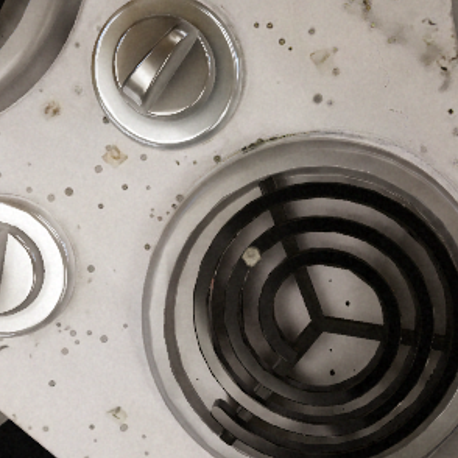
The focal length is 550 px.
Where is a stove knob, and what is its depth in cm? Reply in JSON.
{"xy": [147, 70], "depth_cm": 18.0}
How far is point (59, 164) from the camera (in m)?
0.20
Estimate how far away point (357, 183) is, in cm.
20.0
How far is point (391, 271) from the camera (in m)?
0.20
